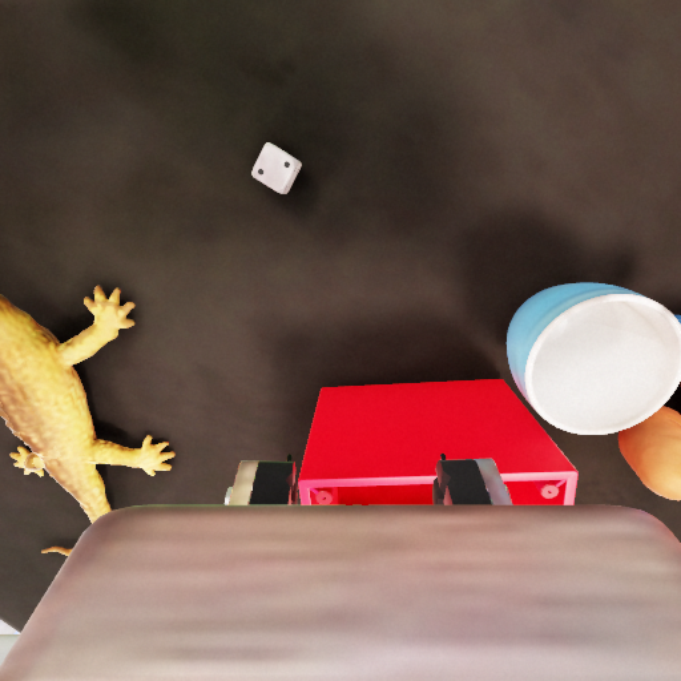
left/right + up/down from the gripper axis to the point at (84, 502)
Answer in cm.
15.8cm to the left; 11.2cm down
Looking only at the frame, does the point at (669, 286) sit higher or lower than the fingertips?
higher
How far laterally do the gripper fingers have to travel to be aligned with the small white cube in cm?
4.0cm to the left
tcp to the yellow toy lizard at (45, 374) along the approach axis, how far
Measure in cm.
8.4cm
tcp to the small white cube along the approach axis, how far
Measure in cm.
10.8cm
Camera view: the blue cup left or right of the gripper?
right
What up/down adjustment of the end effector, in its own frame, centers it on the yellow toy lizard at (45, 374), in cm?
2.5cm down
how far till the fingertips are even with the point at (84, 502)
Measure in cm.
7.7cm
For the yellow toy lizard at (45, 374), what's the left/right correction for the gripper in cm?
15.2cm to the left
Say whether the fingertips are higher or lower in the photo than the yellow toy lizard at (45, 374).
lower
